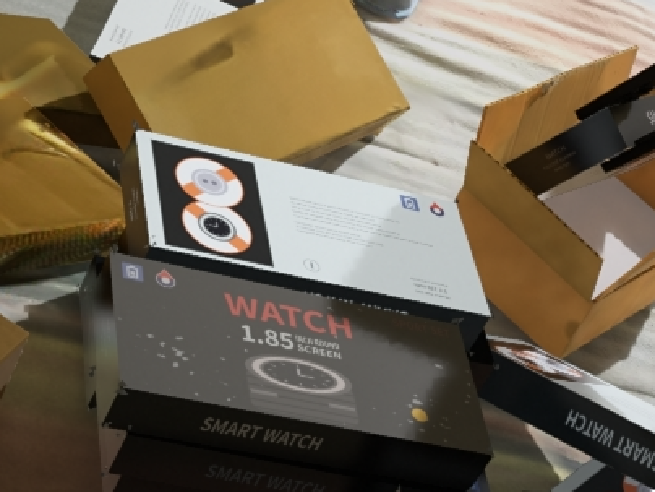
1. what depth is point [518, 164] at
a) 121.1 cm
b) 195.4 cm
a)
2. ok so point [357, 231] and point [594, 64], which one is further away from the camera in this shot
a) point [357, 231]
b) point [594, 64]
b)
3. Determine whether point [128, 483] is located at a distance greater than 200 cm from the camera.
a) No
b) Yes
a)
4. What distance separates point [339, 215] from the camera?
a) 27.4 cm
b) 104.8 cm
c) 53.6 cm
b)
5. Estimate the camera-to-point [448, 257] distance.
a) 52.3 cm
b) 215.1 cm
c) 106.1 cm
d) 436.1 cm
c)
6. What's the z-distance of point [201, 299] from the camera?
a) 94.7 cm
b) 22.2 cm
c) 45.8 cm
a)
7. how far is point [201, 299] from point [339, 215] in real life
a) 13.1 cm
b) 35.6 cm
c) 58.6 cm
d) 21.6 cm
a)
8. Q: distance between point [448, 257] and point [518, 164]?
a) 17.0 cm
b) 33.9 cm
a)
